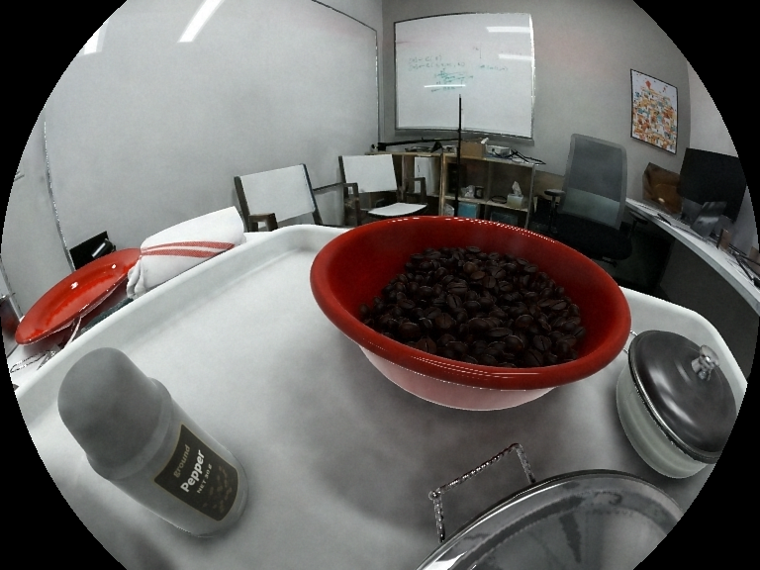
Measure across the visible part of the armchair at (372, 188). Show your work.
Actual size: about 57.6 cm
Endpoints: (343, 191), (425, 183)
Size in the image = sqrt((425 - 343)^2 + (191 - 183)^2) = 82 px
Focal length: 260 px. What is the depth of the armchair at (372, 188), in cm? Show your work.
Depth = focal length * actual size / size in the image = 260 * 57.6 / 82 = 182.6 cm
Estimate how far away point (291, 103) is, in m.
1.309
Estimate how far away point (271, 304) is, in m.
0.190
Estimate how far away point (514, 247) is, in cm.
17.6
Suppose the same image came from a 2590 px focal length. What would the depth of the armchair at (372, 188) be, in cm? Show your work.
Depth = focal length * actual size / size in the image = 2590 * 57.6 / 82 = 1819.3 cm
